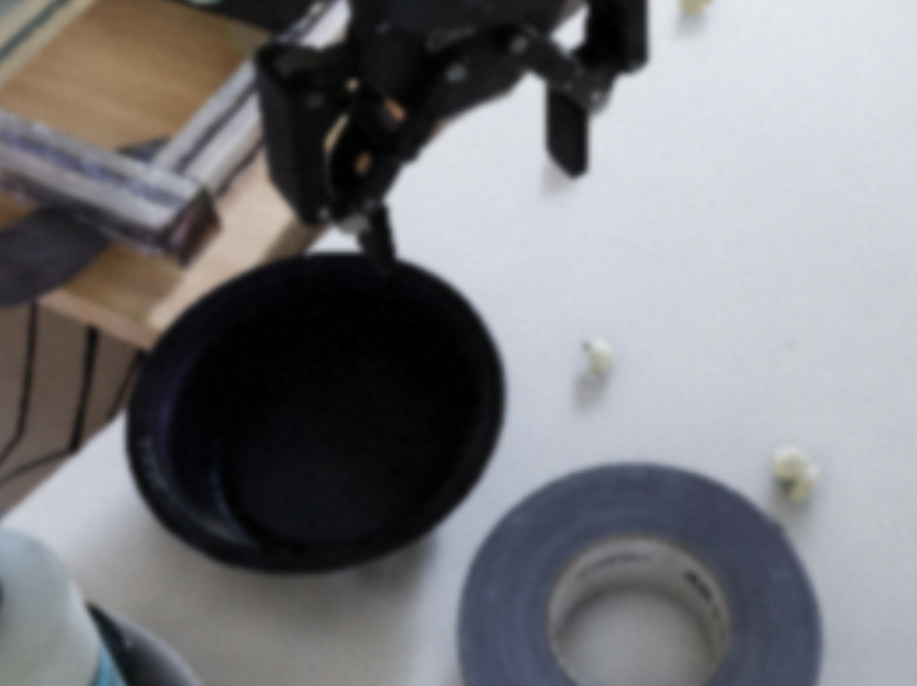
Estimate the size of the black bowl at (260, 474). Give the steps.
Actual span ≈ 18.0 cm
Edge pixels: (126, 414), (504, 414)
Apparent span = 504 - 126 = 378 px
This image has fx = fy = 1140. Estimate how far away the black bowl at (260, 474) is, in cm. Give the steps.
Distance from the camera = focal length · actual span / apparent span = 1140 · 18.0 / 378 = 54.3 cm
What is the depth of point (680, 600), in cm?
53.7
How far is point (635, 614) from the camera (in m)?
0.53
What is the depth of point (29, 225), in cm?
65.8
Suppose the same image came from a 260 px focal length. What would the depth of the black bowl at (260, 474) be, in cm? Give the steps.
Distance from the camera = focal length · actual span / apparent span = 260 · 18.0 / 378 = 12.4 cm
